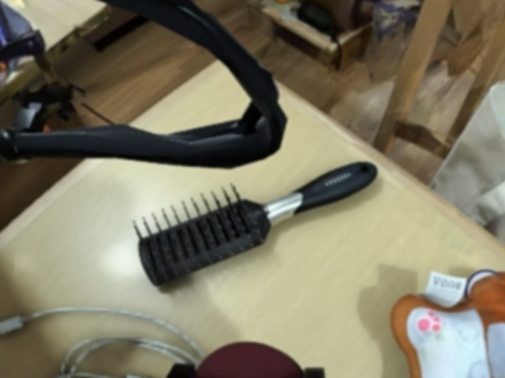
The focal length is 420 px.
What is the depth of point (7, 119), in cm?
141.0
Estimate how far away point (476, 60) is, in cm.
158.4
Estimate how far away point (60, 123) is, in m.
1.394
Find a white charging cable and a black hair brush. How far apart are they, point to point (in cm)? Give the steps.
White charging cable: pixel (14, 322), depth ≈ 29.6 cm
Black hair brush: pixel (151, 254), depth ≈ 33.6 cm
Difference in the image plane ≈ 14.4 cm
Depth difference = 33.6 − 29.6 = 4.0 cm
Total distance = √(difference in the image plane² + depth difference²) = √(14.4² + 4.0²) = 14.9 cm
